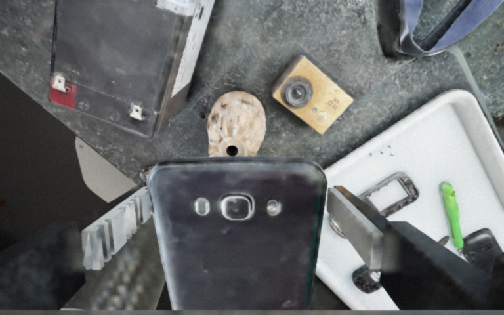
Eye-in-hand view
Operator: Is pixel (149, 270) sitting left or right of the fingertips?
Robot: Confirmed: left.
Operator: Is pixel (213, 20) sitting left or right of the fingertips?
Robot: Confirmed: left.
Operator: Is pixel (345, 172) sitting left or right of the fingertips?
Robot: Confirmed: right.
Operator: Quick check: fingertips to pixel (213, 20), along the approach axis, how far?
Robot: About 13.3cm.
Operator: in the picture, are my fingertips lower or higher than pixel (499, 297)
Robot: The fingertips are higher in the picture.
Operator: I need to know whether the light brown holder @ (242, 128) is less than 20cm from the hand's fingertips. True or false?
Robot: true
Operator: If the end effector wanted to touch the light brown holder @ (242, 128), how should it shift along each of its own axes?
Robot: It's 0.2cm to the left, 2.5cm up and 9.0cm forward.
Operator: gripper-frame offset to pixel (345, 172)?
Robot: In gripper coordinates, the offset from the fingertips to pixel (345, 172) is 10.9cm to the right, 3.1cm down and 16.9cm forward.
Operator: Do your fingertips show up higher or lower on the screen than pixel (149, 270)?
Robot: The fingertips are higher in the photo.
